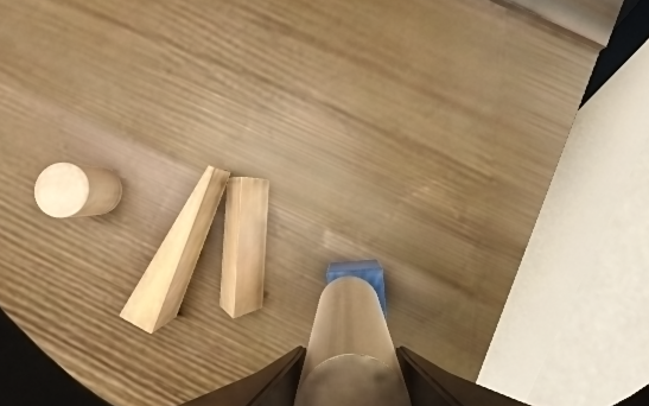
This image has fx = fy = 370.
| camera-nearest of the wooden wedge at (164, 296) and the tall wooden cylinder at (337, 381) | the tall wooden cylinder |
| range to point (129, 303) | 0.203m |
| distance from the wooden wedge at (164, 296) to the tall wooden cylinder at (337, 381) | 0.139m |
| Distance (the wooden triangular prism at (237, 238), point (262, 298)) | 0.044m |
